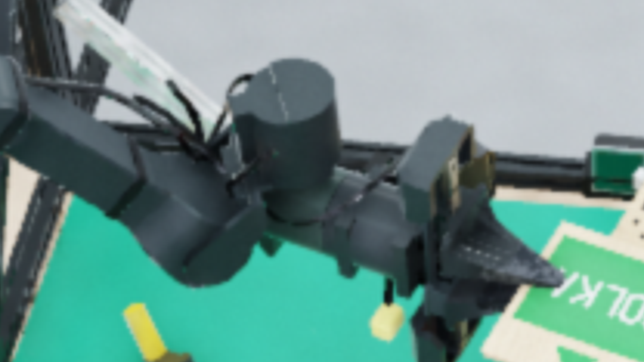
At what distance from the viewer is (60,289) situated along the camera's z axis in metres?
2.085

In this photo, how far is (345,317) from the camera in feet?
6.702

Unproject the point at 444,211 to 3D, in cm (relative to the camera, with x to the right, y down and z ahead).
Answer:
(7.6, 1.9, 174.0)

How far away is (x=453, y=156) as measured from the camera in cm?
171.0

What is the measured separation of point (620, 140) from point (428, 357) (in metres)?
0.340

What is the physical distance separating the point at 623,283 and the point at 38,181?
573 millimetres

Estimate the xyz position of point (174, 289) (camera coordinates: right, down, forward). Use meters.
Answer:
(-0.108, 0.080, 2.075)

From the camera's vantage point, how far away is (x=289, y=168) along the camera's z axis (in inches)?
68.99

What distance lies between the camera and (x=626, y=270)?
1.744 m

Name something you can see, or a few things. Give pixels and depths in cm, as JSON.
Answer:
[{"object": "polka board", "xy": [623, 304], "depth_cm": 172.5}]

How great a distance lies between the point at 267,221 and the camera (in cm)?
180.0

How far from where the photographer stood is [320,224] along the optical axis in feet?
5.842

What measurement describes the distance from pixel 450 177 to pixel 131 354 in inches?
15.96

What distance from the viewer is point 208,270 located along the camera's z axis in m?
1.783
